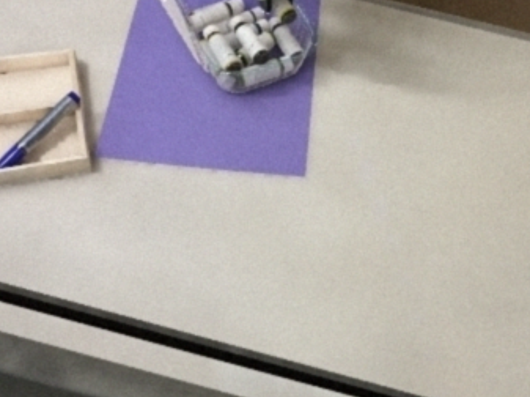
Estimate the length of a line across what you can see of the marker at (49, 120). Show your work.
Actual size ≈ 9.3 cm
Edge pixels: (20, 149), (76, 95)
Size in pixels = sqrt((76 - 20)^2 + (149 - 95)^2) = 78 px
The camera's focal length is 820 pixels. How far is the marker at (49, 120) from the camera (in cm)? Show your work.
Distance = focal length * actual size / size in pixels = 820 * 9.3 / 78 = 97.8 cm
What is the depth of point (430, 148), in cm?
106.5
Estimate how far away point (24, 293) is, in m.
0.914
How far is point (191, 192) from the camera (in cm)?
99.1
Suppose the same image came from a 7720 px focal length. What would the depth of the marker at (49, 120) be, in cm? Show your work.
Distance = focal length * actual size / size in pixels = 7720 * 9.3 / 78 = 920.5 cm
